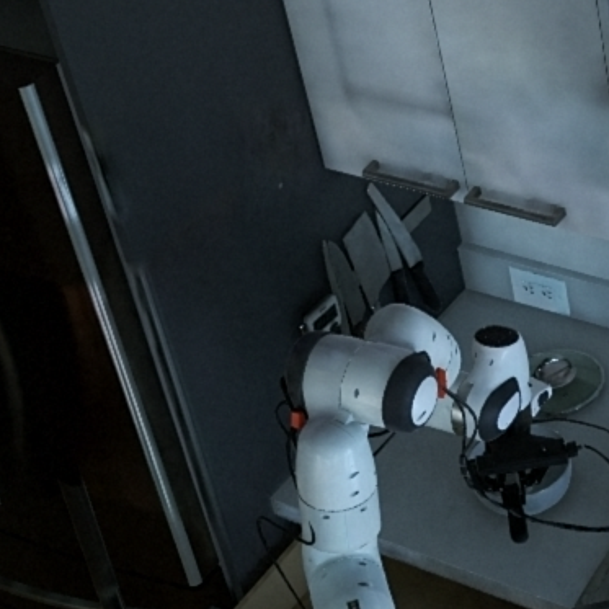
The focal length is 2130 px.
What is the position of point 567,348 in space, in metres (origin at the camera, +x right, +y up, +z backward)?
(0.482, -0.081, -3.905)

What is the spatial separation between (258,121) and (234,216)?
15.9 cm

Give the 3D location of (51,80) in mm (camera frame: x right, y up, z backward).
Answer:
(-365, 323, -3086)

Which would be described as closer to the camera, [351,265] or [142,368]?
[142,368]

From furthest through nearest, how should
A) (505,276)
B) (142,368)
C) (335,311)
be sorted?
(505,276) → (335,311) → (142,368)

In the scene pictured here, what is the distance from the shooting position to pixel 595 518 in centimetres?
355.7

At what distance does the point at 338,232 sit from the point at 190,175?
43.7cm

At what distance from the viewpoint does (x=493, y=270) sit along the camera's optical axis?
402.1cm

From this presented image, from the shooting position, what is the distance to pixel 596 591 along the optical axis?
3.429m

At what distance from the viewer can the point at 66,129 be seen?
10.287 feet

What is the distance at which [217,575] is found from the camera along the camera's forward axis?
3717mm

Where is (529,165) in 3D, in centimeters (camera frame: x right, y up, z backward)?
(35.1, 21.7, -332.2)

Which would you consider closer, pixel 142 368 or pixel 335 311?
pixel 142 368

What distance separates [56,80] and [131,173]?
22.0cm

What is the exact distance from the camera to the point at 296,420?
2898mm

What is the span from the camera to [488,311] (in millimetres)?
4037

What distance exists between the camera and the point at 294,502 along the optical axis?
3.742m

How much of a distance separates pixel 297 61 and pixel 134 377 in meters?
0.587

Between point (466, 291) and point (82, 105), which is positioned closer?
point (82, 105)

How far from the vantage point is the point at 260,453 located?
370.4cm

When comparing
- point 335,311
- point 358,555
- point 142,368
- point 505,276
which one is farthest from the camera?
point 505,276

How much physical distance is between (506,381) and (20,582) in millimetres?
1197

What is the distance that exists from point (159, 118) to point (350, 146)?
412 millimetres
